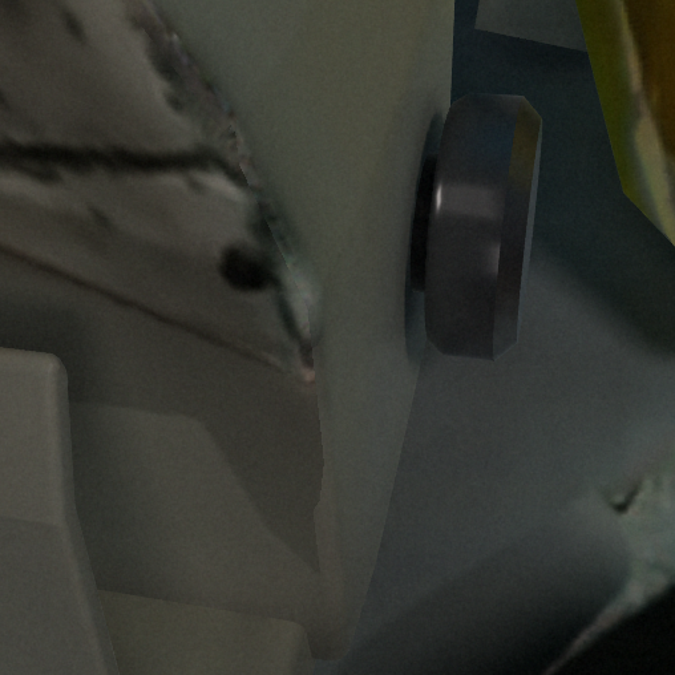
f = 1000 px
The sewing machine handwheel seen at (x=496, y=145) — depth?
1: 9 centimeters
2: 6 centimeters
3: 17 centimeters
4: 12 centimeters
3
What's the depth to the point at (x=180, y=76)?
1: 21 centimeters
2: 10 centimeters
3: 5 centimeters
2
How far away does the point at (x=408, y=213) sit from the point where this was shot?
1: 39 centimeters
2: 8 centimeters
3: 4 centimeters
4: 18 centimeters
4
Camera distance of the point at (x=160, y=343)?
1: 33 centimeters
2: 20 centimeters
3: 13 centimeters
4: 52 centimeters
3
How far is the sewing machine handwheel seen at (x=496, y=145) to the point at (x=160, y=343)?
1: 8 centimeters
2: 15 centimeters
1
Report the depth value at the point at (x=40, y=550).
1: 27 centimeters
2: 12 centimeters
2
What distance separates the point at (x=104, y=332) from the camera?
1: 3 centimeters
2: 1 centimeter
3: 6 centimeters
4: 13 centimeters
4
